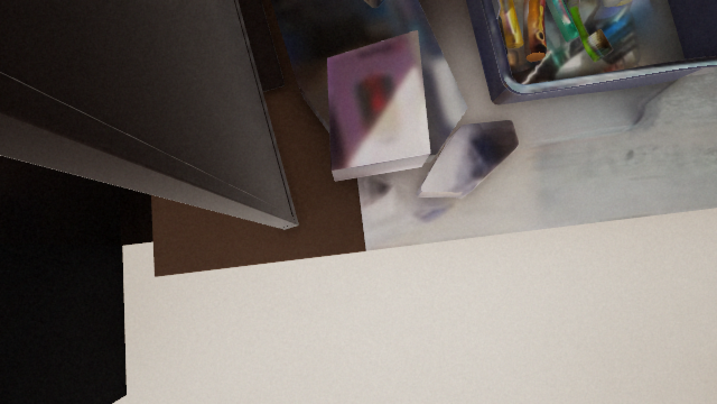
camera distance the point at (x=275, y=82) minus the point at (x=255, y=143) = 0.123 metres.
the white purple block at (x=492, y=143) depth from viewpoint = 0.369 metres.
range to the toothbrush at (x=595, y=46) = 0.379 metres.
